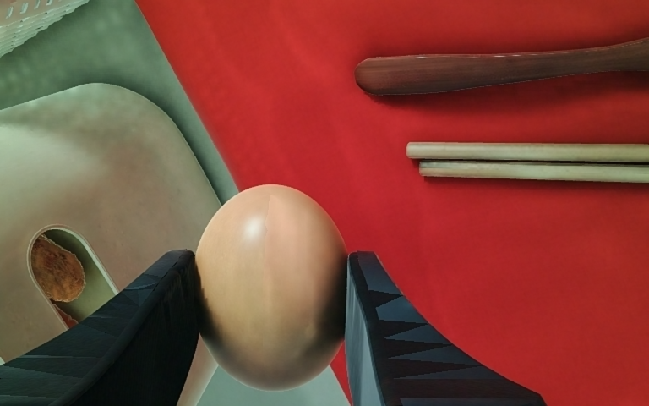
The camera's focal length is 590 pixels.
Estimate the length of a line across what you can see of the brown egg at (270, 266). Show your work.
Physical size ≈ 5.1 cm
Endpoints: (265, 391), (274, 184)
Size in pixels = √((274 - 265)² + (391 - 184)²) = 207 px
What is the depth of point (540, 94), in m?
0.224
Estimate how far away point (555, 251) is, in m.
0.254
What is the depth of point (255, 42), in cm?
23.9
